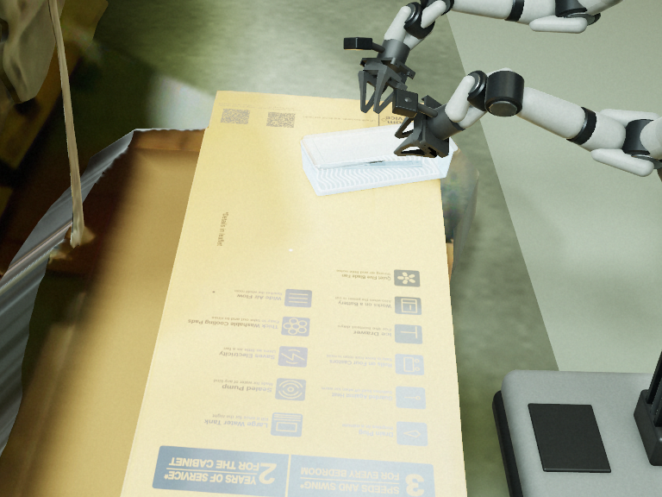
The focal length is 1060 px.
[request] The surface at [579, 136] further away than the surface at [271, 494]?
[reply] yes
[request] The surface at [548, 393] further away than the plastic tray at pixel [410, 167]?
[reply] yes
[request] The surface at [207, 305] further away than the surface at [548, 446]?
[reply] no
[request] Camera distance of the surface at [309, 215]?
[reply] 1.96 m
